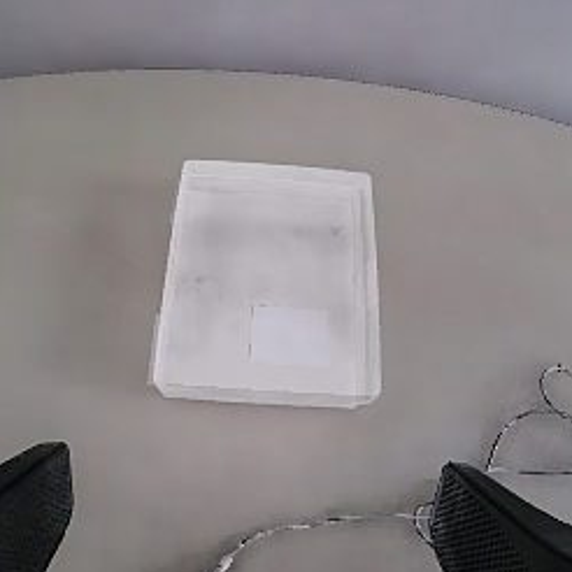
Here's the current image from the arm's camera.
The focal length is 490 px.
teleop here, will the white rectangular case at [256, 261] fit between the pads at 0.046 meters open?
No
